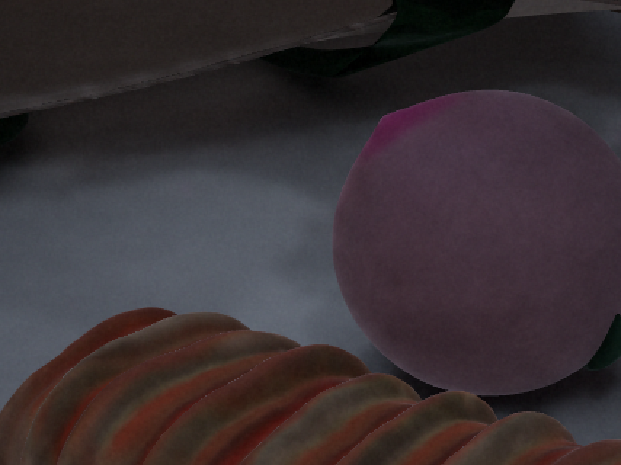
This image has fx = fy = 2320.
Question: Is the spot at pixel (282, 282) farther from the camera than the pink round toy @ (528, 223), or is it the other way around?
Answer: the spot at pixel (282, 282)

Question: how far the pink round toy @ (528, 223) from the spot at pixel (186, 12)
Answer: 0.300 m

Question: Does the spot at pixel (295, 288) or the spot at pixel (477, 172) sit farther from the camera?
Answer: the spot at pixel (295, 288)

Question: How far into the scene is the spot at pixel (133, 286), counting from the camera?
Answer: 0.545 m

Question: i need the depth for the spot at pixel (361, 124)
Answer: 0.654 m

